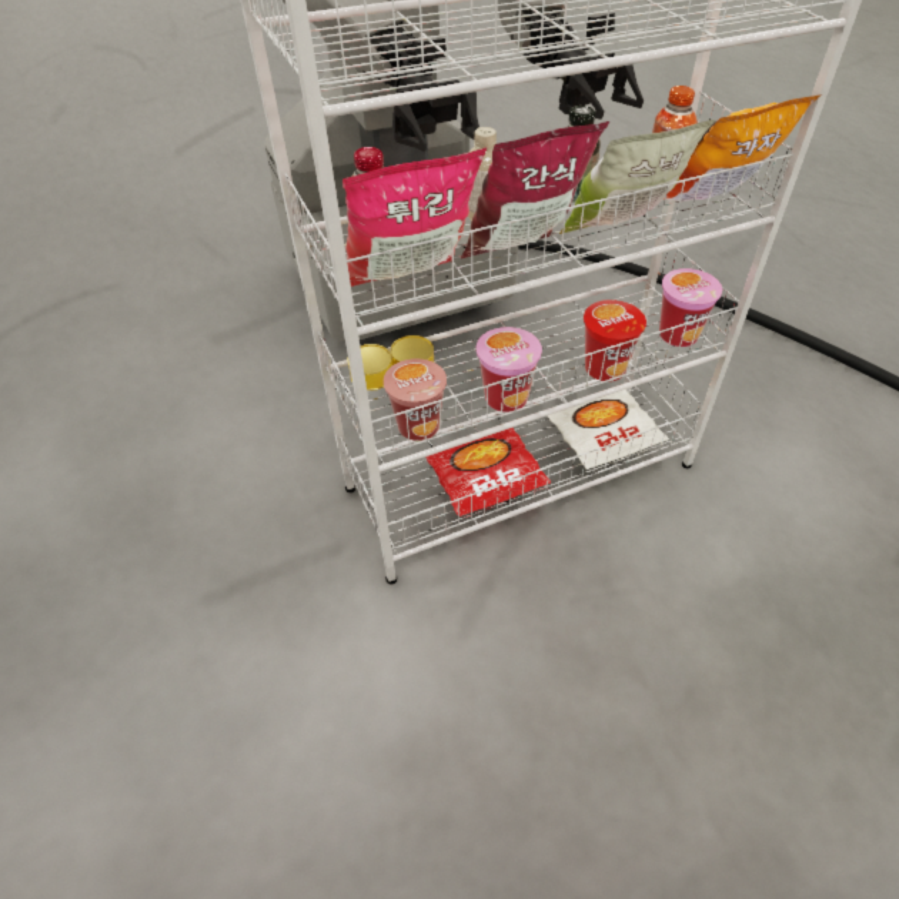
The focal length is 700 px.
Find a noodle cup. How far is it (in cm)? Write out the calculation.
Location: (431, 380)
Edge pixels: (386, 391), (445, 373)
Span in the image = √((445 - 386)² + (391 - 373)²) = 62 px
True span ≈ 9.5 cm
Depth = focal length × true span / span in the image = 700 × 9.5 / 62 = 107.3 cm
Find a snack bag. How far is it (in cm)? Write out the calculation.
Location: (395, 209)
Edge pixels: (346, 218), (473, 188)
Span in the image = √((473 - 346)² + (218 - 188)²) = 130 px
True span ≈ 15.2 cm
Depth = focal length × true span / span in the image = 700 × 15.2 / 130 = 81.8 cm
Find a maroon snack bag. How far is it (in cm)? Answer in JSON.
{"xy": [540, 186], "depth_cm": 84.1}
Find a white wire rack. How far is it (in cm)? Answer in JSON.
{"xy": [294, 22], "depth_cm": 61.0}
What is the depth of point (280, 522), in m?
1.42
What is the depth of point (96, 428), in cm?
157.9
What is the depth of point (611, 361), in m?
1.18
